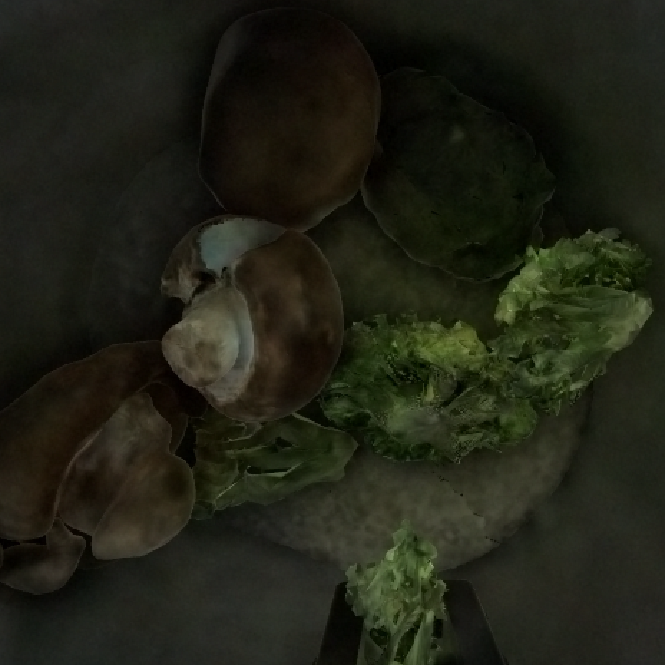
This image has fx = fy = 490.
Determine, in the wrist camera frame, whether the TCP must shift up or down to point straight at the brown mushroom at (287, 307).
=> up
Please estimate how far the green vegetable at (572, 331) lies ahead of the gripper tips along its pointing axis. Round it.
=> around 3 centimetres
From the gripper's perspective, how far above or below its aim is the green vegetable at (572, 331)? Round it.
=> up by 6 centimetres
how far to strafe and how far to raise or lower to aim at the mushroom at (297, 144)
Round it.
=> left by 3 centimetres, up by 11 centimetres
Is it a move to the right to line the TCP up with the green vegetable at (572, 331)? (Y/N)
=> Y
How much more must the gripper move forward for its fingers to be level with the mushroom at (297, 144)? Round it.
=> around 1 centimetre
